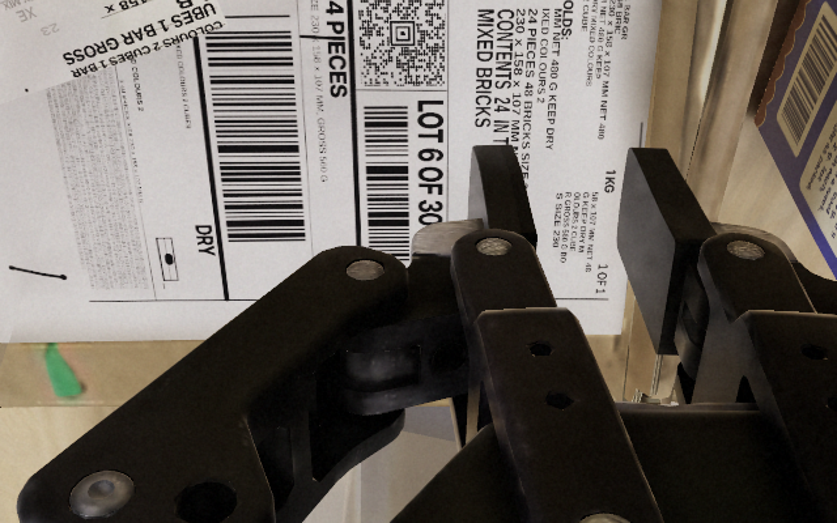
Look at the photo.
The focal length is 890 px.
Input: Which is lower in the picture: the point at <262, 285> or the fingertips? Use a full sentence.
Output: The point at <262, 285> is lower in the picture.
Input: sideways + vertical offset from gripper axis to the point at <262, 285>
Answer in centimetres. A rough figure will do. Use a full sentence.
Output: In gripper coordinates, pointing the fingers straight at the point at <262, 285> calls for a shift of 7 cm left and 6 cm down.
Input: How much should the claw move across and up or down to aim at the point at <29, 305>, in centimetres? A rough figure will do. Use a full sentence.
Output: The planar move that aligns the end effector with the point at <29, 305> is 14 cm left and 6 cm down.
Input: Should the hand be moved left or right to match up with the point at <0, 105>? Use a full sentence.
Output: To line up with the point at <0, 105>, the gripper must shift left.
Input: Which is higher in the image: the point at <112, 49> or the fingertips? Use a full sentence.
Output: In the image, the point at <112, 49> appears higher than the fingertips.
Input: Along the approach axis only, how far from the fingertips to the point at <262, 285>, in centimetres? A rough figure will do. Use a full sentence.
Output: Moving straight along its axis, the tool tip reaches the level of the point at <262, 285> after 6 cm.
